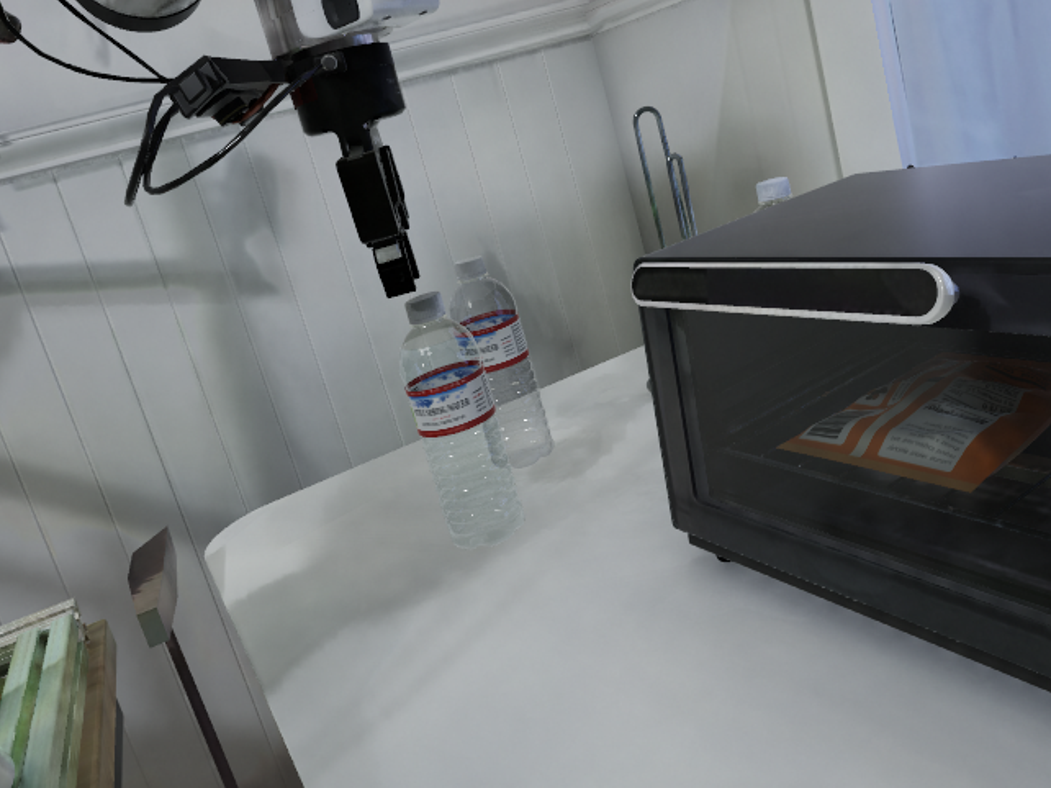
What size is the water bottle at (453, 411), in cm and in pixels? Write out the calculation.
Physical size ≈ 17.8 cm
Opposite edges: (428, 321), (492, 545)
Apparent size = √((492 - 428)² + (545 - 321)²) = 233 px
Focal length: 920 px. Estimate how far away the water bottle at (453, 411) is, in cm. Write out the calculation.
Distance = focal length · physical size / apparent size = 920 · 17.8 / 233 = 70.3 cm
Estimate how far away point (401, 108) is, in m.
0.650
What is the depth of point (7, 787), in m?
0.456
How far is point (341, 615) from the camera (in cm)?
66.6
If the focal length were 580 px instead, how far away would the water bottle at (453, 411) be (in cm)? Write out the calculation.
Distance = focal length · physical size / apparent size = 580 · 17.8 / 233 = 44.3 cm
